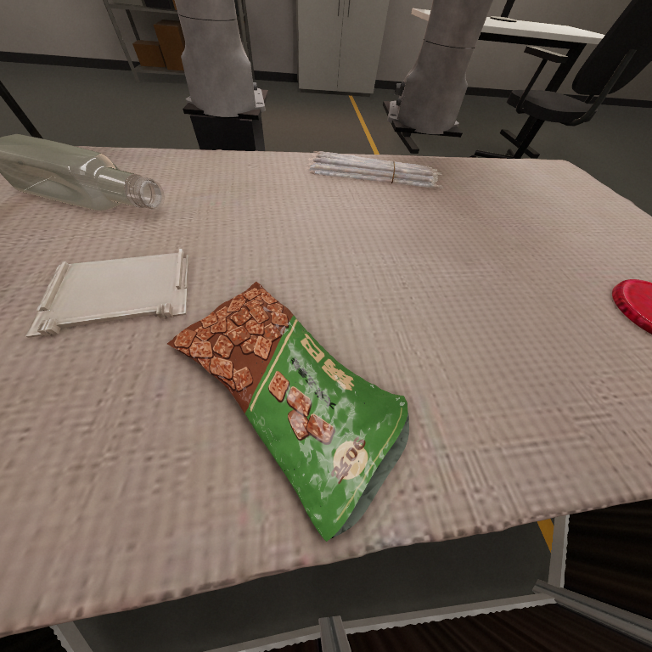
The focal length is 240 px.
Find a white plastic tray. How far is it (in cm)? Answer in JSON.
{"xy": [116, 300], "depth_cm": 25.8}
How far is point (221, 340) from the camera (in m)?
0.22
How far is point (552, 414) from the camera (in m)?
0.23
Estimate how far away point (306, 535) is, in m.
0.17
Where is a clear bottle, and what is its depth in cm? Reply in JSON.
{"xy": [85, 168], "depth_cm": 30.0}
